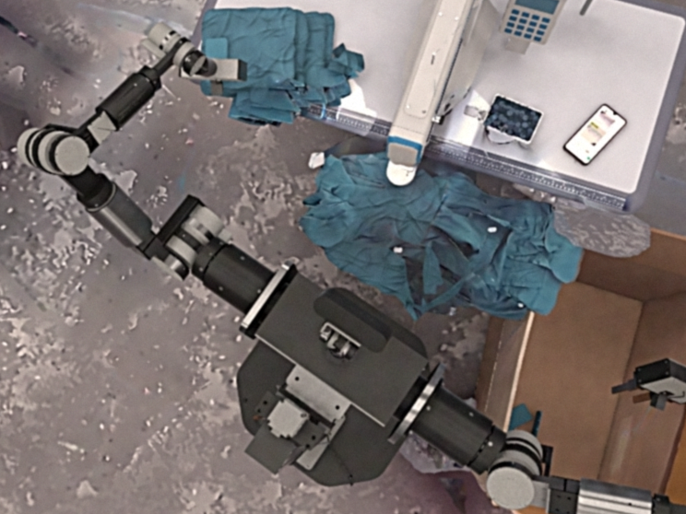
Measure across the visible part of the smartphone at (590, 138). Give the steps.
Actual size ≈ 16.4 cm
Edges: (572, 158), (616, 111)
Apparent size = √((616 − 572)² + (158 − 111)²) = 64 px
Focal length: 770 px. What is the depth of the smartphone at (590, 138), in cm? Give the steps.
Depth = focal length × actual size / apparent size = 770 × 16.4 / 64 = 197.3 cm
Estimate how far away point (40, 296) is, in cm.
277.2
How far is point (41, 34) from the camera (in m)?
2.970
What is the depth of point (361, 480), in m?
2.228
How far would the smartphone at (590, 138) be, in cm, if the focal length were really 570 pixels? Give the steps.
Depth = focal length × actual size / apparent size = 570 × 16.4 / 64 = 146.1 cm
